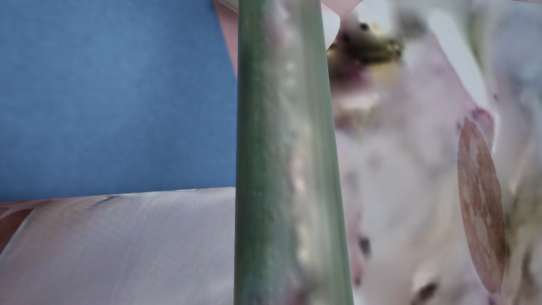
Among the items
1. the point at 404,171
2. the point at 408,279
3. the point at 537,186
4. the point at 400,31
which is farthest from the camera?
the point at 537,186

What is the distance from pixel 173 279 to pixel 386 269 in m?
0.136

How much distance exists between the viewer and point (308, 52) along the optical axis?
115 millimetres

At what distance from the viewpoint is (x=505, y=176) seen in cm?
40.5

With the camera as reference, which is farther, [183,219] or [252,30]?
[183,219]

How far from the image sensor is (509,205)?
1.306 ft

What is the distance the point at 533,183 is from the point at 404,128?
0.509 ft

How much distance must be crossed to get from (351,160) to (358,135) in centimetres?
1.9

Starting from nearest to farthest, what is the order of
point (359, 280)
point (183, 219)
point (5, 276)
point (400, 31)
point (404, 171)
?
point (5, 276) → point (183, 219) → point (359, 280) → point (404, 171) → point (400, 31)

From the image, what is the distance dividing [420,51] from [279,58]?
29.3cm

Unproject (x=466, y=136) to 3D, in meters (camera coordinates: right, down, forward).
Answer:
(0.146, -0.012, 0.387)

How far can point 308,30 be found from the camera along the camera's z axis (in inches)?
4.69

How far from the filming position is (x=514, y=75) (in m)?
0.451

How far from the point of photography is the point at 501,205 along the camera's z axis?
1.286 feet

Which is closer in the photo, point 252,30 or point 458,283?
point 252,30

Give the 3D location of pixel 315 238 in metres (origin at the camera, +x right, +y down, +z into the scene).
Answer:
(0.008, 0.015, 0.091)

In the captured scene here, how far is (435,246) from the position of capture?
337 mm

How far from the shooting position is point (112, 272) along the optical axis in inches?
8.42

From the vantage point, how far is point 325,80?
116mm

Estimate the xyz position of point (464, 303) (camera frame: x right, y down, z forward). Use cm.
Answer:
(12.7, 9.9, 34.0)

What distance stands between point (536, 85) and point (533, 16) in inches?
3.02

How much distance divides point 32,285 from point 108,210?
0.040 meters

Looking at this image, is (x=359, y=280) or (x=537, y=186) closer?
(x=359, y=280)
